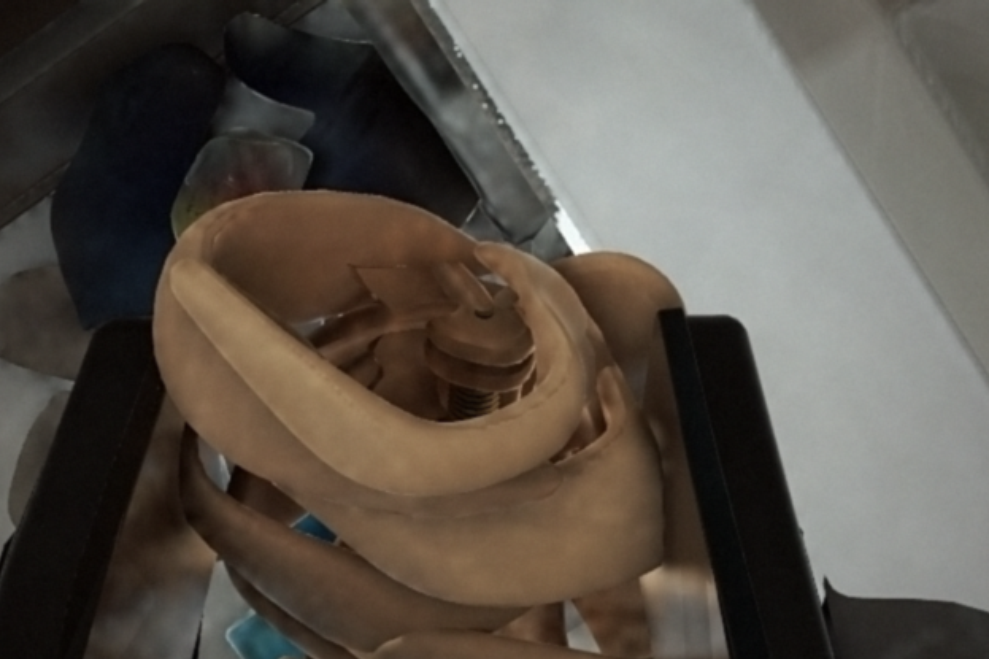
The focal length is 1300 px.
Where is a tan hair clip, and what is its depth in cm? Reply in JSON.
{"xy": [388, 413], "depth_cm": 7.2}
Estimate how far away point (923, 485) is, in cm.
24.9
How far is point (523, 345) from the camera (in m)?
0.101
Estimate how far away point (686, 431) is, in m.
0.084
